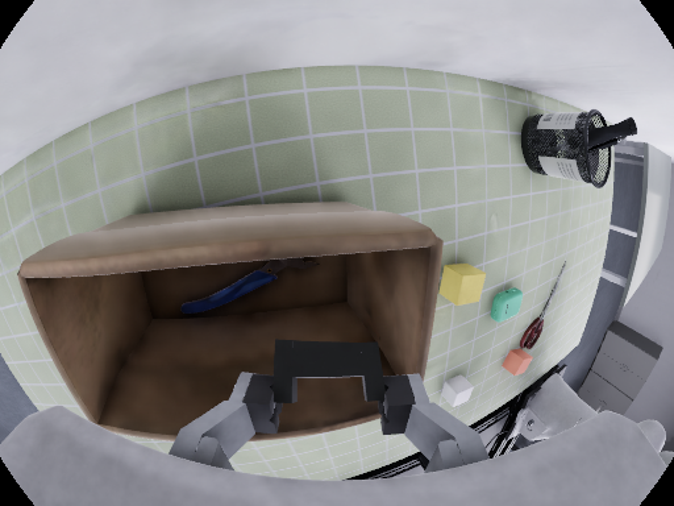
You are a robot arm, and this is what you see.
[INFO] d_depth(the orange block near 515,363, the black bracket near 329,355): 27 centimeters.
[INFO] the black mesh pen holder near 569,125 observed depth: 19 centimeters.
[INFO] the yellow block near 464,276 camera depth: 25 centimeters.
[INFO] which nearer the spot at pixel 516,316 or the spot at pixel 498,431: The spot at pixel 516,316.
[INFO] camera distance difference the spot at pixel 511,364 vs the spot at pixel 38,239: 22 centimeters.
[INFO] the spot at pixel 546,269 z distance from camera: 35 centimeters.
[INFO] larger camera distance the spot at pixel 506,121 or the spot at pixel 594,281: The spot at pixel 594,281.
